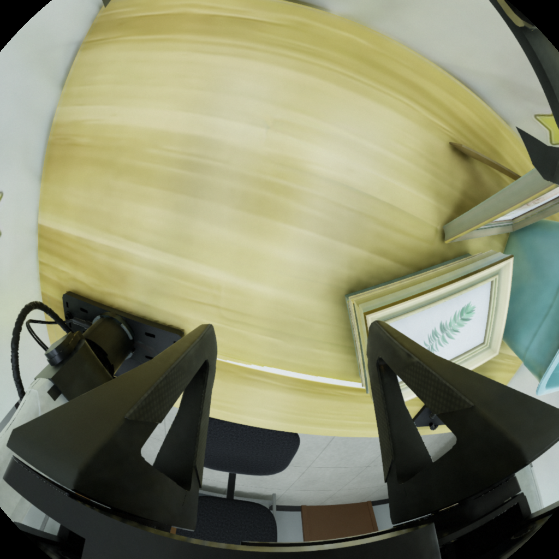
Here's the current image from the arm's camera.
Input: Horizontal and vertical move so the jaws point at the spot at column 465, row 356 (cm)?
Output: 22.6 cm right, then 13.4 cm down
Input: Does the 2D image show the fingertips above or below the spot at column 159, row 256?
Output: below
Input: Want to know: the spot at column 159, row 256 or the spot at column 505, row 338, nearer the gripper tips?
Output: the spot at column 159, row 256
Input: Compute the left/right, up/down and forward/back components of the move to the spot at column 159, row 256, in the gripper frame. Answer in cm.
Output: 14.3 cm left, then 4.1 cm down, then 16.6 cm forward
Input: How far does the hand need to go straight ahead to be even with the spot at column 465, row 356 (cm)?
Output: 8.4 cm
